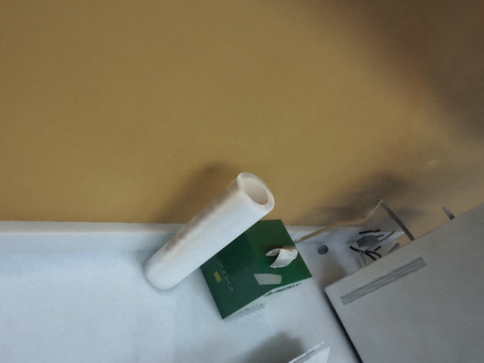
**Jaw opening for the white paper towel roll, in cm?**
5.4

**I'd like the distance from the camera to the white paper towel roll. Report lengths in cm.**
44.2

**What's the distance to the tissue at x=290, y=253 from the camera position, in cm?**
49.6

